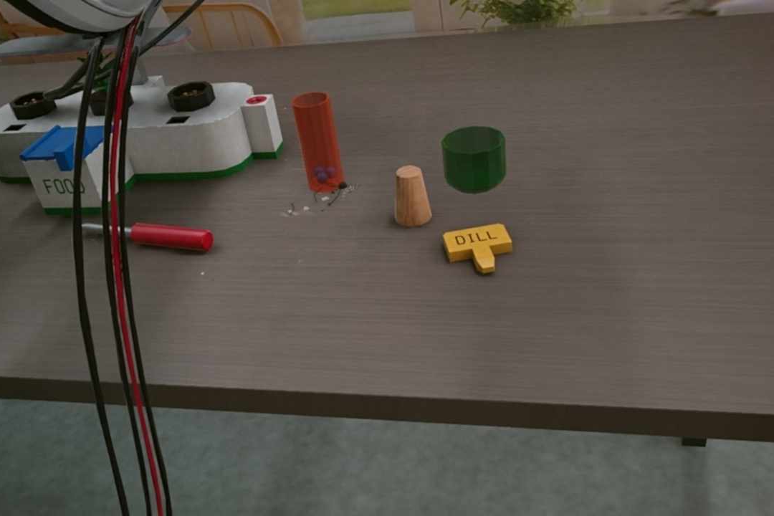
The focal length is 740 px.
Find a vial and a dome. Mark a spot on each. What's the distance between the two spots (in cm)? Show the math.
Vial: at (317, 130), depth ≈ 70.1 cm
Dome: at (471, 163), depth ≈ 67.0 cm
Offset across the image ≈ 14.6 cm
Depth offset = 70.1 − 67.0 = 3.1 cm
Straight-line distance = √(offset across the image² + depth offset²) = √(14.6² + 3.1²) = 14.9 cm
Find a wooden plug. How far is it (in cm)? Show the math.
Pixel: (407, 213)
Edges: (401, 167), (415, 226)
Apparent size = √((415 − 401)² + (226 − 167)²) = 61 px
Real size ≈ 5.4 cm
Depth = focal length × real size ÷ apparent size = 740 × 5.4 ÷ 61 = 65.5 cm
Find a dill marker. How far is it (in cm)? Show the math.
Pixel: (466, 241)
Edges: (448, 255), (511, 244)
Apparent size = √((511 − 448)² + (255 − 244)²) = 64 px
Real size ≈ 5.3 cm
Depth = focal length × real size ÷ apparent size = 740 × 5.3 ÷ 64 = 61.3 cm
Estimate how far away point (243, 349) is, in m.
0.557
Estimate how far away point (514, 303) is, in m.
0.557
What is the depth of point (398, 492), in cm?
132.8
